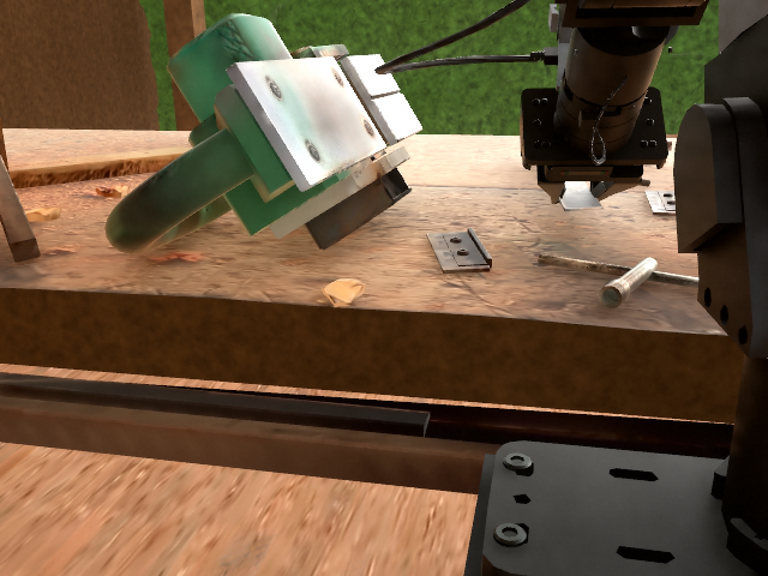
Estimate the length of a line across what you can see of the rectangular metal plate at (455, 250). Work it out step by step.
Physical size: about 3.7 cm
Edge pixels: (434, 255), (485, 249)
Apparent size = sqrt((485 - 434)^2 + (255 - 249)^2) = 51 px
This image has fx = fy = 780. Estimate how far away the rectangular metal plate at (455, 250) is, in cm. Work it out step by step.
Depth = focal length * physical size / apparent size = 780 * 3.7 / 51 = 56.6 cm
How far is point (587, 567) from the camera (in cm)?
21.5
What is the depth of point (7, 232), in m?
0.582
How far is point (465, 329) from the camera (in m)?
0.466
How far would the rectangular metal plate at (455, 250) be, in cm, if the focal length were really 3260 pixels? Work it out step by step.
Depth = focal length * physical size / apparent size = 3260 * 3.7 / 51 = 236.5 cm
